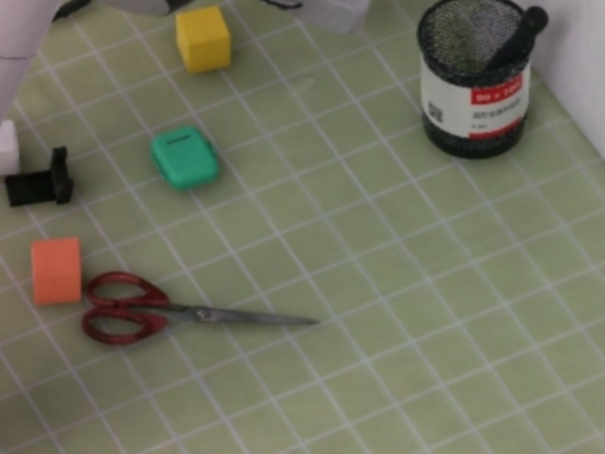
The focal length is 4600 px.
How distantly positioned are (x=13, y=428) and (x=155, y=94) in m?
0.346

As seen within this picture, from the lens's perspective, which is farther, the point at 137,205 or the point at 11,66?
the point at 137,205

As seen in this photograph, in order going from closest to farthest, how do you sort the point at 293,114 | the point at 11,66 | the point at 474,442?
the point at 11,66 < the point at 474,442 < the point at 293,114

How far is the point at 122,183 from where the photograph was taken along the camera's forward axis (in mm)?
3511

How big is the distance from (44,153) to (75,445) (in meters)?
0.288

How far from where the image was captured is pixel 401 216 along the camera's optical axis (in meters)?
3.489

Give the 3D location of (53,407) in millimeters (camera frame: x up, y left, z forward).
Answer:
(-132, 182, 3365)

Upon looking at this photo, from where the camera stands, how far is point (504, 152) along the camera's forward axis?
3.528 metres

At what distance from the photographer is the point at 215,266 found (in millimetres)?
3456

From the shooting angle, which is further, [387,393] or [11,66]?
[387,393]

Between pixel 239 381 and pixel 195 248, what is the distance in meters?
0.134

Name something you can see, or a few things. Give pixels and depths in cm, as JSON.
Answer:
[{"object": "green earphone case", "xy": [186, 156], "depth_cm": 350.2}, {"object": "red handled scissors", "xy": [150, 326], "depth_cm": 340.5}, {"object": "yellow block", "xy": [201, 35], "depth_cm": 356.7}, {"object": "black bracket", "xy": [52, 184], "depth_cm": 350.5}, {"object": "orange block", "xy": [64, 270], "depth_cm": 340.7}, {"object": "black mesh pen holder", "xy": [482, 128], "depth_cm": 349.8}]

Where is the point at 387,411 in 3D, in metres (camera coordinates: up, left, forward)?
(-0.135, -0.062, 3.362)

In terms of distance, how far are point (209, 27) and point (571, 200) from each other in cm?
31.6

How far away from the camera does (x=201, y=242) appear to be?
11.389 feet

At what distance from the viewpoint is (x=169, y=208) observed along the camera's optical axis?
3.494 m

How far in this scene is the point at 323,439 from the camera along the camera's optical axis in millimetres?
3346

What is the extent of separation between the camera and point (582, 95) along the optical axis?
351.9cm
